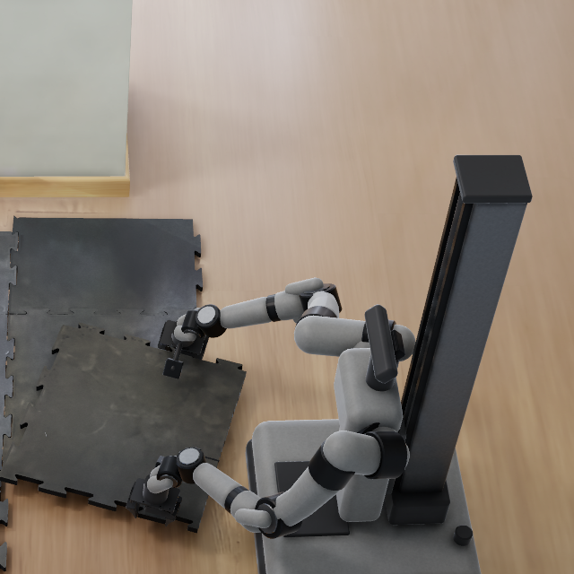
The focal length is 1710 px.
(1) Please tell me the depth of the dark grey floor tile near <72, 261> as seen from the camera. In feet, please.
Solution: 14.7
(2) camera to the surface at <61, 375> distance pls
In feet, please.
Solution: 13.7
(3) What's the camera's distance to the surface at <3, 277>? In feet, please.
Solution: 14.5
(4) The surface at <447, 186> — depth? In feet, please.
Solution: 15.8
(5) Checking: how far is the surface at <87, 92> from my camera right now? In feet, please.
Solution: 14.4
